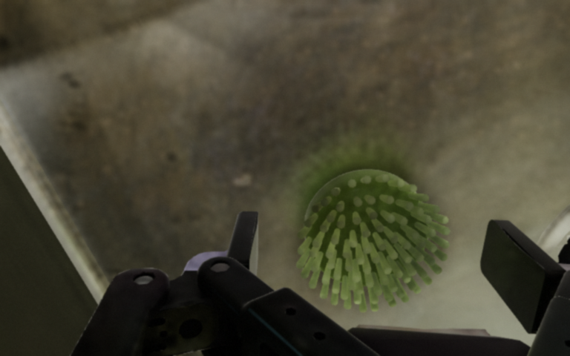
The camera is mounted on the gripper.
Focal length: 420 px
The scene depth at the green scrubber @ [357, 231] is 170 mm.
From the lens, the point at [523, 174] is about 189 mm away.
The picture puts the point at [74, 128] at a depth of 180 mm.
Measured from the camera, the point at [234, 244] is 128 mm away.
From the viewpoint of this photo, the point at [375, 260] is 160 mm away.
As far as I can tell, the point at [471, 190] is 192 mm from the camera.
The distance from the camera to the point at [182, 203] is 193 mm.
